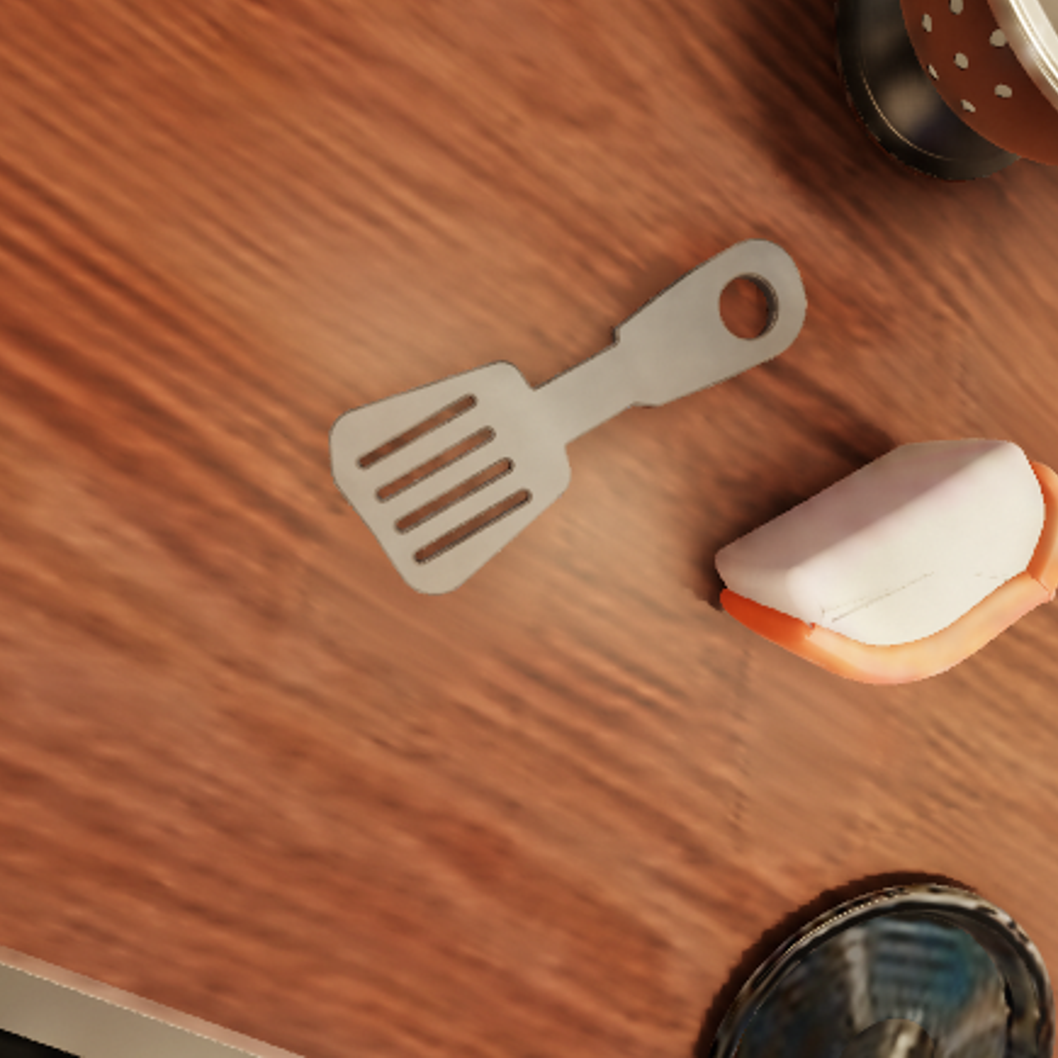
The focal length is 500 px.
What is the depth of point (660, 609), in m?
0.106
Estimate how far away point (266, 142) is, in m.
0.087
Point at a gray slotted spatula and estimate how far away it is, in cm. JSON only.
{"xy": [601, 387], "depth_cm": 9.6}
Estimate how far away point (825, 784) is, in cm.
11.6
